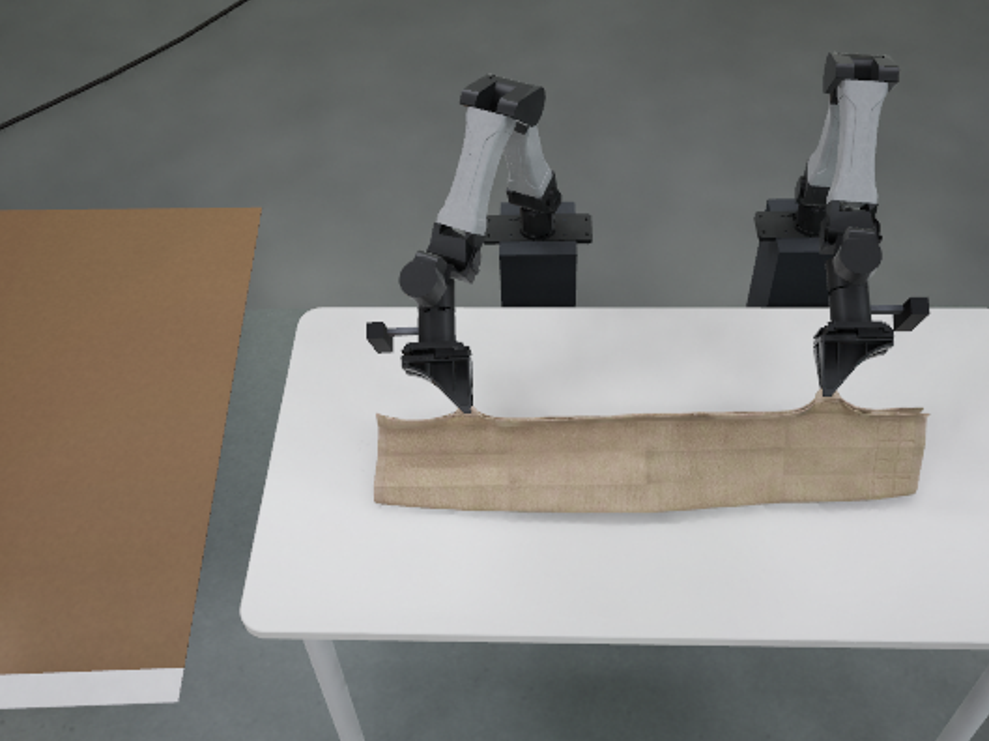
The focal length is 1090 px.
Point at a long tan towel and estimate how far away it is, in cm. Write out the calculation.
Position in the image: (569, 474)
Edge pixels: (376, 468), (925, 442)
Size in pixels = √((925 − 376)² + (468 − 442)²) = 550 px
Actual size ≈ 79.6 cm
Depth = focal length × actual size / size in pixels = 1090 × 79.6 / 550 = 157.8 cm
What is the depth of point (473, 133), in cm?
161.7
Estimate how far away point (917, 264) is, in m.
2.99
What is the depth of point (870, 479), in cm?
158.8
